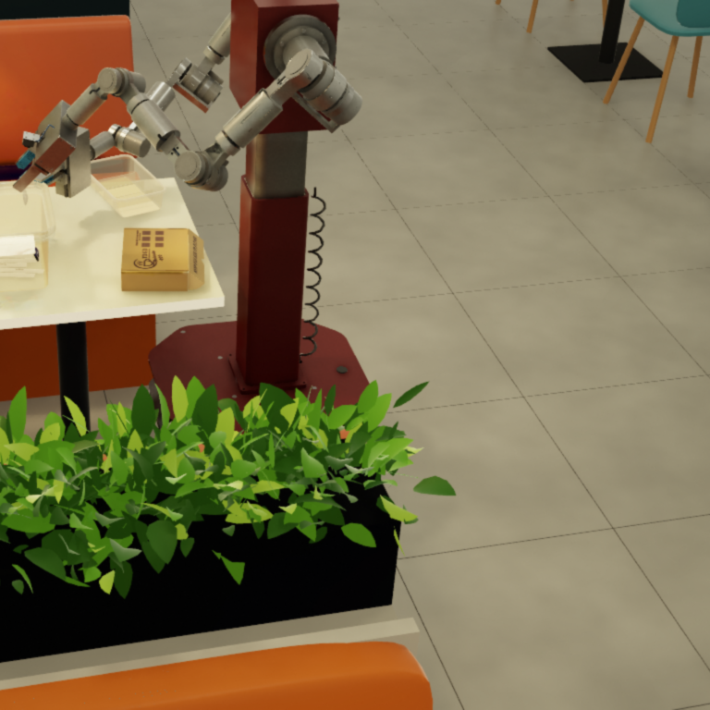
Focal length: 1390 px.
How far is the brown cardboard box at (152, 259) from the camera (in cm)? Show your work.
True span ≈ 18.1 cm
Opposite edges: (122, 259), (201, 259)
Span in the image = 201 - 122 = 79 px
Depth = focal length × true span / span in the image = 1390 × 18.1 / 79 = 318.5 cm
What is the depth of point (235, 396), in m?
3.486
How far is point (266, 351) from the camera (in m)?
3.456
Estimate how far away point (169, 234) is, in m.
3.186
